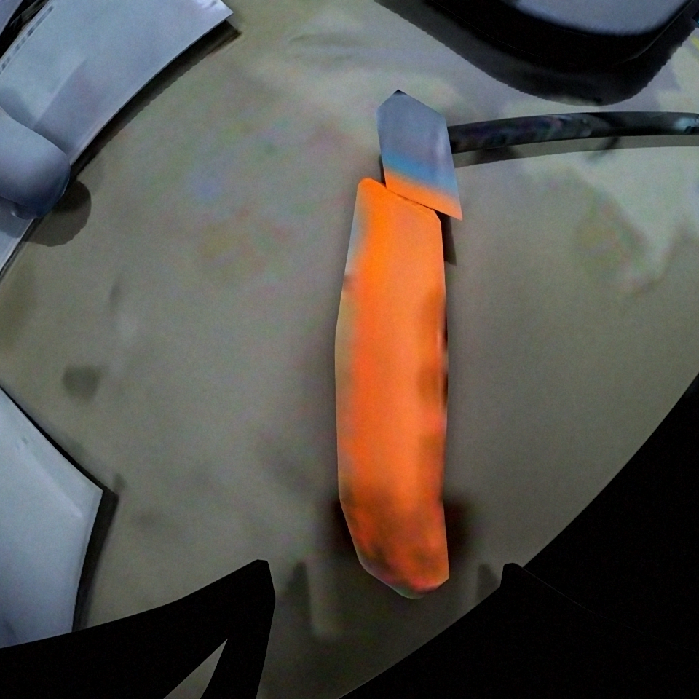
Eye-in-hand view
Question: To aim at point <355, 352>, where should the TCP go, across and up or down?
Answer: 8mm to the left, then 53mm up

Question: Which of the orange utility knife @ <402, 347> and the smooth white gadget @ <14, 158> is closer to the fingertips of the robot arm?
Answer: the orange utility knife

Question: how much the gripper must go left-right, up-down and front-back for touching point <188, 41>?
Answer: 75mm to the left, then 166mm up, then 52mm forward

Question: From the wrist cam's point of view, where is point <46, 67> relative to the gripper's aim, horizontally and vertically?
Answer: 151mm to the left, then 175mm up

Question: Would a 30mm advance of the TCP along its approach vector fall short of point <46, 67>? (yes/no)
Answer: yes

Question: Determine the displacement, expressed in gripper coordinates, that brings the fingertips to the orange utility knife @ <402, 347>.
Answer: 4mm to the right, then 53mm up, then 31mm forward

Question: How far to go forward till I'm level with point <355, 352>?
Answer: 29mm

